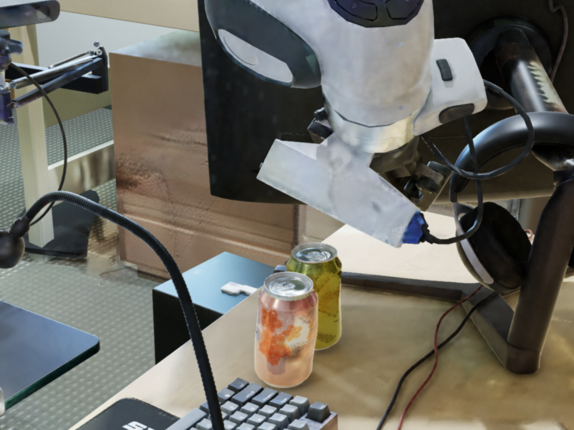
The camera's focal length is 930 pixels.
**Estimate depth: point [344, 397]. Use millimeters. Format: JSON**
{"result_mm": 1030}

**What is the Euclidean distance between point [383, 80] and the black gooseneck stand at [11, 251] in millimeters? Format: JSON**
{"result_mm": 325}

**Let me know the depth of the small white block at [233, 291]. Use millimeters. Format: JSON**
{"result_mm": 1928}

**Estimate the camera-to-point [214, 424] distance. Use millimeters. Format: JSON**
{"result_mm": 554}

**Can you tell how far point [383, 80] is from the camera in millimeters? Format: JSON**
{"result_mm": 669}

